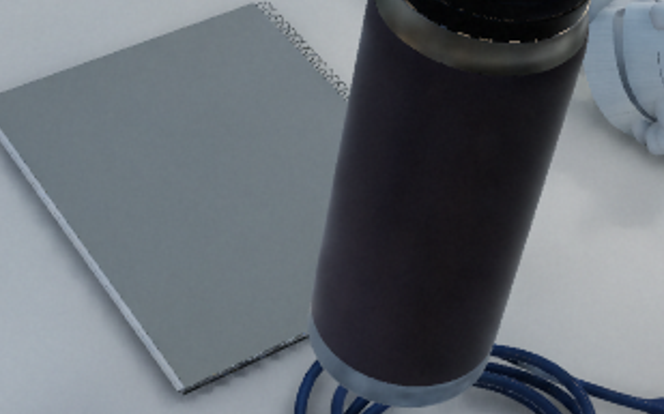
Prompt: Please estimate how far the notebook @ column 138, row 181 lies from the dark purple water bottle @ column 420, row 172. Answer in centimeters. Just the number.
Response: 39.8

Prompt: Q: distance between the spot at column 190, row 211 and the spot at column 243, row 262 (centimeters)? Just the number.
Response: 5.3

Prompt: is the dark purple water bottle @ column 420, row 172 nearer to camera compared to the notebook @ column 138, row 181
Response: yes

Prompt: Guess how far the spot at column 190, row 211 is from the lens. Answer in centimeters. Just the number.
Response: 97.4

Prompt: Could you tell me how far apart the spot at column 11, row 245 and the spot at column 370, row 69 really are (centimeters)? Just the number.
Response: 41.0

Prompt: In this picture, how far from the camera is the spot at column 11, row 245 (centimeters)? Just the number.
Response: 96.4

